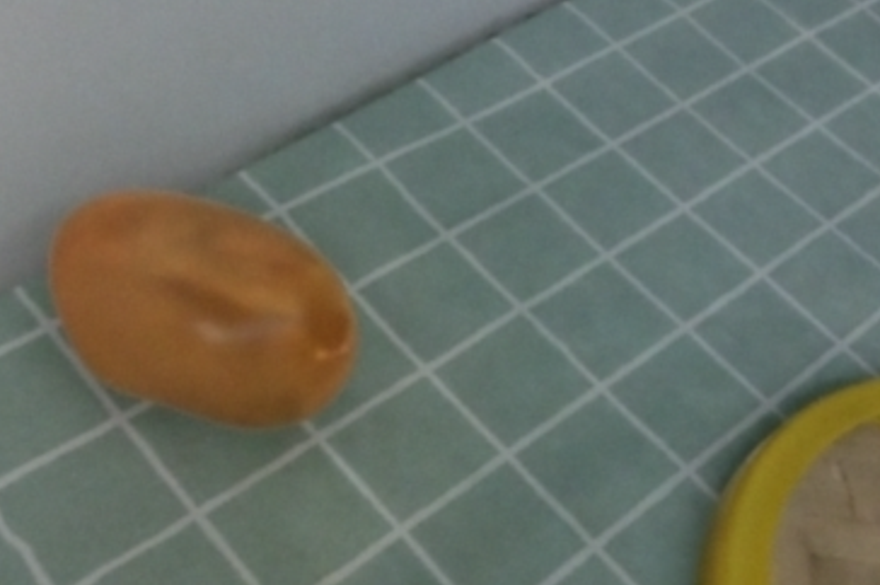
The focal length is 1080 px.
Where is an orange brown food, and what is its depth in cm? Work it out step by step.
Location: (259, 291)
Edge pixels: (48, 257), (355, 359)
Size in the image = sqrt((355 - 48)**2 + (359 - 257)**2) = 324 px
True size ~ 9.1 cm
Distance = focal length * true size / size in the image = 1080 * 9.1 / 324 = 30.3 cm
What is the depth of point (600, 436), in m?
0.356
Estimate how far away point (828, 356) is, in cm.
39.2
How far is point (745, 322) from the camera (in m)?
0.394
